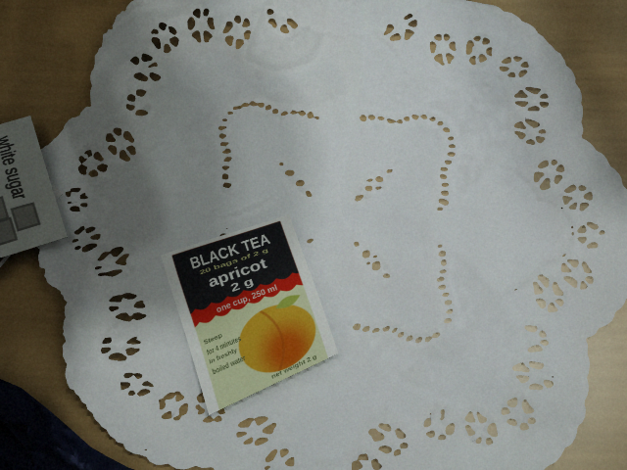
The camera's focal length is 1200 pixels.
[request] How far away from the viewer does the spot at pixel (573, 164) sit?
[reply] around 19.9in
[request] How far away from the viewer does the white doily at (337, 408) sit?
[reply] around 18.5in
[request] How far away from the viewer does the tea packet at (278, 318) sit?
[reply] around 18.7in
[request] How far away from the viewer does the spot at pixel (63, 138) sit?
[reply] around 19.6in
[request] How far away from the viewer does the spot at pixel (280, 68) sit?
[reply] around 20.2in
